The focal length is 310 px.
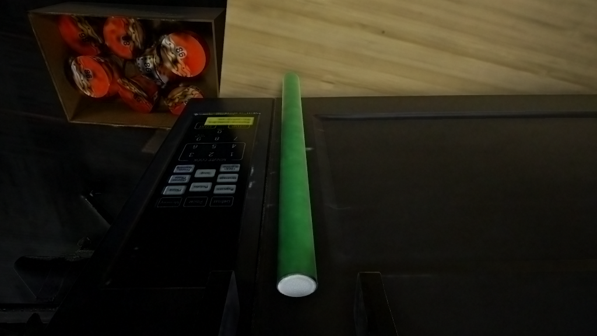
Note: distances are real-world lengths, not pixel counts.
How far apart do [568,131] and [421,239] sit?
0.636ft

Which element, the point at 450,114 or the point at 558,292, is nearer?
the point at 558,292

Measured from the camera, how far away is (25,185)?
4.823 feet

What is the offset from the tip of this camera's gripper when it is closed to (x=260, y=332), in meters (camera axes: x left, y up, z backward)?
(0.014, -0.022, -0.012)

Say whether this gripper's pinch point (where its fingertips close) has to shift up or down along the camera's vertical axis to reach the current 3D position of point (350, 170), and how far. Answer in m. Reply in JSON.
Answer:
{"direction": "up", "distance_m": 0.040}

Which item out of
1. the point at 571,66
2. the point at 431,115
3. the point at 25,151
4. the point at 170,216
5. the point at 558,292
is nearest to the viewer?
the point at 558,292

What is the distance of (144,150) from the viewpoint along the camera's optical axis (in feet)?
4.55

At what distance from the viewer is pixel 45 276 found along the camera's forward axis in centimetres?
118.6

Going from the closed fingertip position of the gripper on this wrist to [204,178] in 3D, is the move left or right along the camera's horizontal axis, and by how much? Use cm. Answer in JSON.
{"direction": "left", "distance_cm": 5.9}

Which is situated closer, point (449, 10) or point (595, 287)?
point (595, 287)

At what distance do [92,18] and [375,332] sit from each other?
1259mm

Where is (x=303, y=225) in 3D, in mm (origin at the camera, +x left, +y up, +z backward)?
(-2, -23, -124)

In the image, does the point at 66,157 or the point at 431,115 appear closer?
the point at 431,115

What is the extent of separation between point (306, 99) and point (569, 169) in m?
0.21

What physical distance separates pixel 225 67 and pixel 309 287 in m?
0.25

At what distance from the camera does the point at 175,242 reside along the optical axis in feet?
0.51

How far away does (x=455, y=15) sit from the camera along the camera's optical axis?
10.90 inches

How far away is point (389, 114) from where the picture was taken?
0.896ft

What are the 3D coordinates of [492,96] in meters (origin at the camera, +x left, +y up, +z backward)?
(-0.193, 0.071, -0.306)

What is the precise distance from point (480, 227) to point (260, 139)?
0.15 meters

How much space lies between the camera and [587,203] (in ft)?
0.59

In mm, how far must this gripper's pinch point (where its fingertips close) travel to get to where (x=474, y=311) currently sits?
77

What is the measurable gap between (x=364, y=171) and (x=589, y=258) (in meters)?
0.12

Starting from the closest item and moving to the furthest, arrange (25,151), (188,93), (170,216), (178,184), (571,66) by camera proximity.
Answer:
(170,216) < (178,184) < (571,66) < (188,93) < (25,151)

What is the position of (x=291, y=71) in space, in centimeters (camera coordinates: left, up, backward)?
(0.7, 9.4, -30.3)

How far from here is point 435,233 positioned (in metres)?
0.16

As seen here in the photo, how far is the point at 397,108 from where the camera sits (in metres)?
0.28
